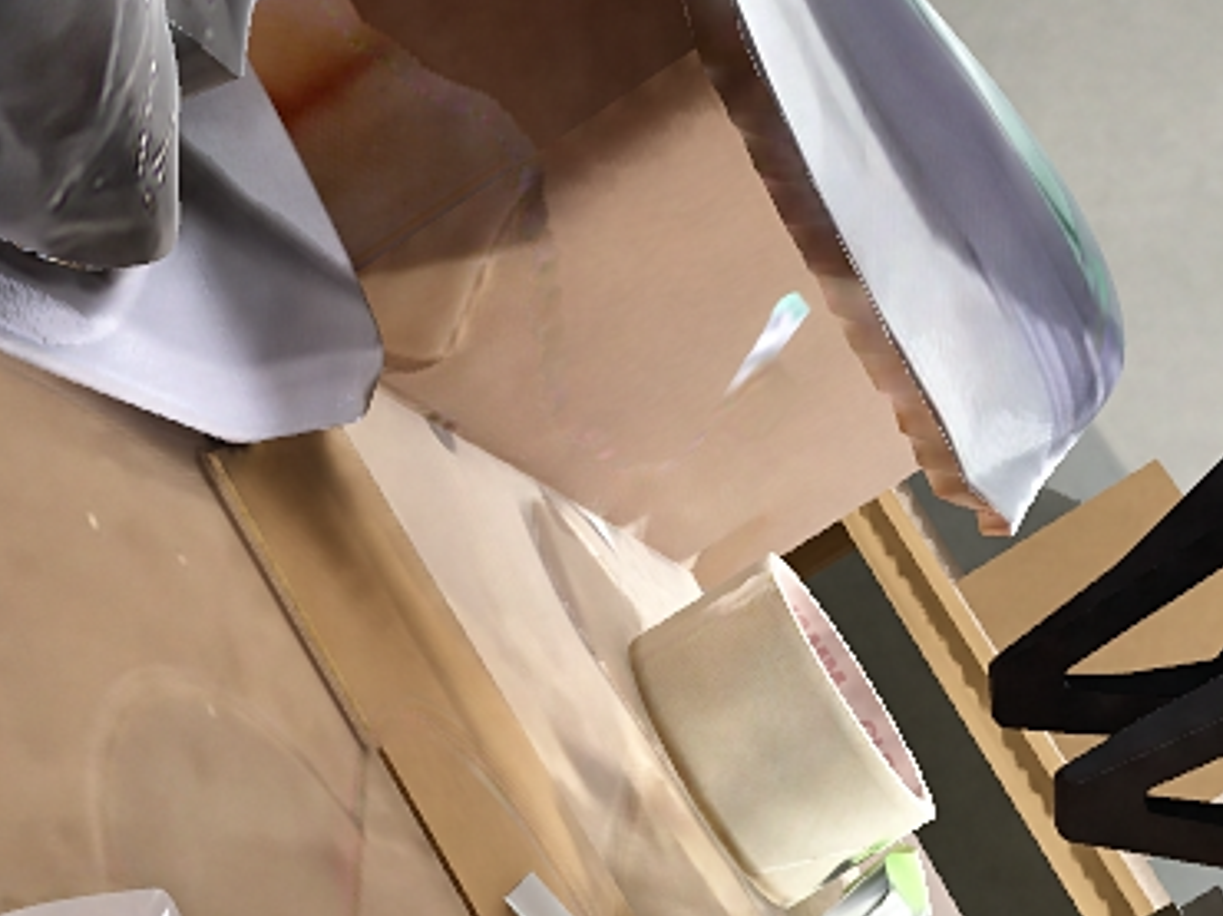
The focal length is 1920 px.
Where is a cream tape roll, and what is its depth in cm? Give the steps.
Pixel: (811, 758)
Endpoints: (694, 602), (859, 865)
Span in pixels = √((859 − 694)² + (865 − 602)²) = 310 px
Physical span ≈ 8.7 cm
Distance from the camera = focal length × physical span ÷ span in pixels = 1920 × 8.7 ÷ 310 = 53.9 cm
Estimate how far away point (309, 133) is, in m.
0.441
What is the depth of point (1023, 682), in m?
0.368
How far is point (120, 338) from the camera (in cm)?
32.0
